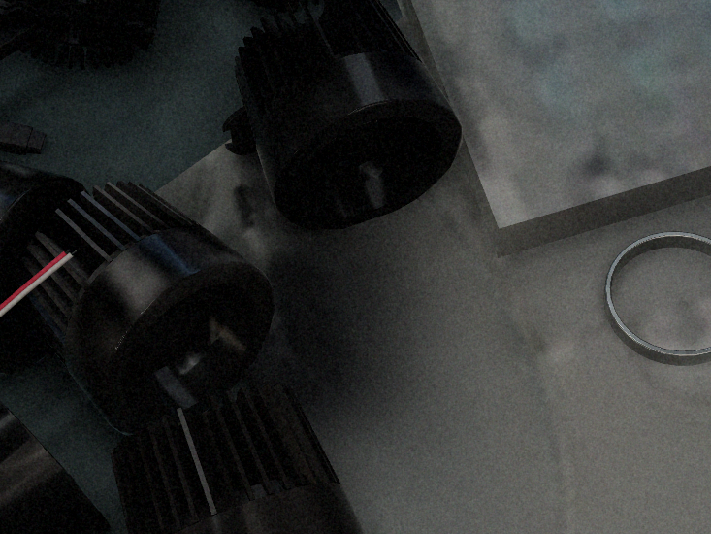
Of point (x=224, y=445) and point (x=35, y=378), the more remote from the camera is point (x=35, y=378).
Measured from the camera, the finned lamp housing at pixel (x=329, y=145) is 50.8 centimetres away.
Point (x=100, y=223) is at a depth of 47.9 centimetres.
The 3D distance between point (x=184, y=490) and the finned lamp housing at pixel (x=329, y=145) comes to 13.4 centimetres.
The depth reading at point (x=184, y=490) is 41.7 centimetres.
